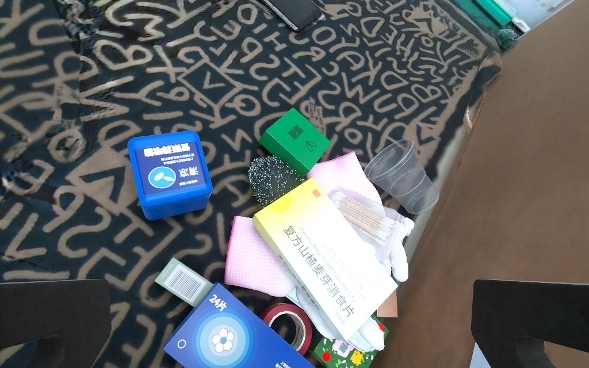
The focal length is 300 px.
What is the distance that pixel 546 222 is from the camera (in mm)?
236

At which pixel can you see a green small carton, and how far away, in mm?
(297, 135), 309 mm

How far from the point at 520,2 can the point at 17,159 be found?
798 mm

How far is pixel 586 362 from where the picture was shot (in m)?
0.151

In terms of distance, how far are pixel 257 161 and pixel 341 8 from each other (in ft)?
0.974

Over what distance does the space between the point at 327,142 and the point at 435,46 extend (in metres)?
0.312

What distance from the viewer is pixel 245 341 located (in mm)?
223

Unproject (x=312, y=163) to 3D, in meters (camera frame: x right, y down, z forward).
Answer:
(0.018, -0.021, 0.300)

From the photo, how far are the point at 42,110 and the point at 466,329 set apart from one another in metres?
0.387

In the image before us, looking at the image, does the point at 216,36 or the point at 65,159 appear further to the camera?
the point at 216,36

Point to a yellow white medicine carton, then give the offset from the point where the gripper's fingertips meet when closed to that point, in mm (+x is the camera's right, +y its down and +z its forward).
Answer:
(320, 266), offset (21, 36, 165)

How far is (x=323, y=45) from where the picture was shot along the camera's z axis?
40.3cm

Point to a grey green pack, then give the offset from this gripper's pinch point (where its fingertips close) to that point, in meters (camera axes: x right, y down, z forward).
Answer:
(192, 283), offset (-0.079, 0.048, 0.161)

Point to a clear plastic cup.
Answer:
(416, 190)

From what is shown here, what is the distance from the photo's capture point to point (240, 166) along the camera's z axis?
307 mm

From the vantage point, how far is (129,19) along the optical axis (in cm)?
31.5

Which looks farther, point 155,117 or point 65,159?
point 155,117

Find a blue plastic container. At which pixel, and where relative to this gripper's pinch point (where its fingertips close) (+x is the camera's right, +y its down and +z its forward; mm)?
(157,177), offset (-100, -35, 146)

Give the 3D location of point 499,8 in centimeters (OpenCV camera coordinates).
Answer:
(38.7, -33.2, 56.7)

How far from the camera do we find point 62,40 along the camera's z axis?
0.284 metres

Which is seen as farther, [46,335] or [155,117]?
[155,117]

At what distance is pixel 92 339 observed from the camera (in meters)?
0.068
